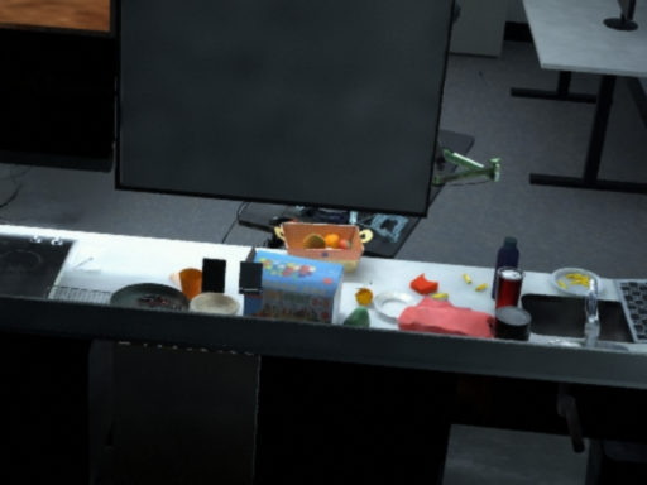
Question: Length of the straight line joining the white plate at (561, 277) and the dark purple bottle at (507, 258)?
Answer: 0.35 m

Question: How far back from the lens is the faucet handle at (590, 329)?
Answer: 4.20 m

Question: For this image, determine the depth of the dark purple bottle at (507, 258).
Answer: 4.39 m

Question: Pixel (437, 111) closer than 8 m to the lens?
Answer: Yep

Question: Measure the straight-line distance from the tape roll at (511, 325) to the dark red tumbler at (506, 287).
Answer: 0.21 m

Question: Depth estimate for the tape roll at (511, 325), please.
Answer: 4.16 m

Question: Estimate, in the real 3D scene, the distance from pixel (49, 358) to the faucet handle at (590, 329).
Answer: 1.72 m

